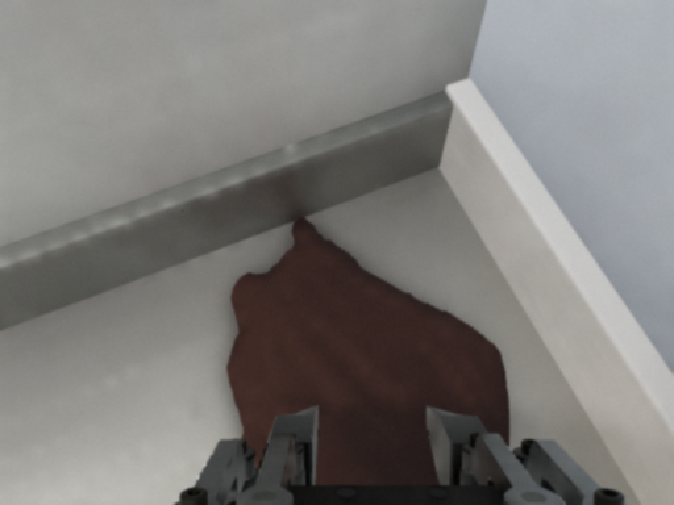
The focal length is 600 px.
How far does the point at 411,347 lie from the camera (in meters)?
0.257

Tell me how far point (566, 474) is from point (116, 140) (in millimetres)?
177

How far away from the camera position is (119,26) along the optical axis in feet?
0.579

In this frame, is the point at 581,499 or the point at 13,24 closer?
the point at 581,499

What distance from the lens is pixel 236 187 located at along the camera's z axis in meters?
0.251

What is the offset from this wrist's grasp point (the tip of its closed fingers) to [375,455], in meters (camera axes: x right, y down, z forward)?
(0.002, 0.020, 0.008)

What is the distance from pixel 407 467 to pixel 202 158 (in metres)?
0.147

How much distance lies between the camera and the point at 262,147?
252 millimetres

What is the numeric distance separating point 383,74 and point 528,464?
0.158 meters

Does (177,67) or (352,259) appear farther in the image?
(352,259)

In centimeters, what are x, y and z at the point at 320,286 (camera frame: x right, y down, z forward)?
(-0.7, 1.5, 26.8)

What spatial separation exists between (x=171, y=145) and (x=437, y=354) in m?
0.137

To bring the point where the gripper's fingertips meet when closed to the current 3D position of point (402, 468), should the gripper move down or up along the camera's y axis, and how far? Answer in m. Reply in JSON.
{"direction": "down", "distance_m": 0.024}

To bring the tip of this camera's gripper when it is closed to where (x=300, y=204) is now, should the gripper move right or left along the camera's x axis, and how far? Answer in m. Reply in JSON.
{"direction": "left", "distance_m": 0.030}

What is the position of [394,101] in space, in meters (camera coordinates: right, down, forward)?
(0.025, -0.065, 0.262)

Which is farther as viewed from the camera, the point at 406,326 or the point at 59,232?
the point at 406,326

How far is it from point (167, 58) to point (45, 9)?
0.039 meters

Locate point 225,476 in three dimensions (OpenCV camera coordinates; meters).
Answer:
(-0.024, 0.048, 0.128)

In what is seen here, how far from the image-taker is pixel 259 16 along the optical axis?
194mm

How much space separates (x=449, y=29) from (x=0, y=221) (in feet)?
0.612

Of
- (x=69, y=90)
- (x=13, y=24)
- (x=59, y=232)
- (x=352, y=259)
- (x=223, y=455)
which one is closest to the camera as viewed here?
(x=223, y=455)

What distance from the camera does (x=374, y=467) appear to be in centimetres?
23.4

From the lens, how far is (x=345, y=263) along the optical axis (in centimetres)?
27.7

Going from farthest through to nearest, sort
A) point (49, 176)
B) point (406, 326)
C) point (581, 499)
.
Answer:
point (406, 326), point (49, 176), point (581, 499)

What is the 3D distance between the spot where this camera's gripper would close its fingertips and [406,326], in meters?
0.046

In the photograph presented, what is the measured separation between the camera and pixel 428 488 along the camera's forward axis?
135 mm

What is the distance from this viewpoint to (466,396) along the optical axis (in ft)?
0.813
